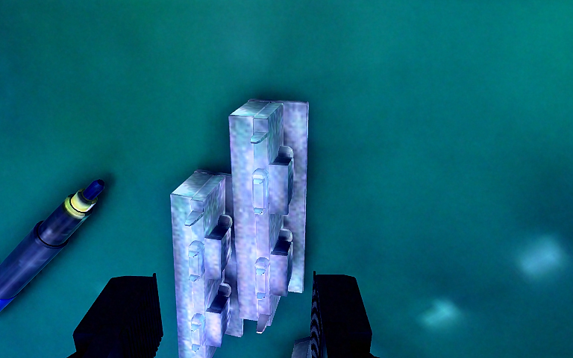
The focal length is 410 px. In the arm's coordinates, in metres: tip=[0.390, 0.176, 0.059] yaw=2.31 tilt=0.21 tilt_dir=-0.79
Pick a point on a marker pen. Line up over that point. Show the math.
Marker pen: pixel (52, 233)
Where the gripper would land: (300, 169)
Error right in the picture ~ -0.114 m
Error up in the picture ~ -0.037 m
Picture right, in the arm's axes = (cos(yaw), sin(yaw)) = (cos(2.31), sin(2.31)) = (-0.674, 0.739)
Picture up, in the arm's axes = (-sin(yaw), cos(yaw)) = (-0.739, -0.674)
Move = error right * picture right + error up * picture up = -0.114 * (-0.674, 0.739) + (-0.037) * (-0.739, -0.674) = (0.104, -0.059) m
New position = tip + move = (0.390, 0.176) + (0.104, -0.059) = (0.494, 0.117) m
Distance to move = sqrt(0.104**2 + (-0.059)**2) = 0.120 m
Lined up to begin with (within 0.02 m)? 0.120 >= 0.02, so no
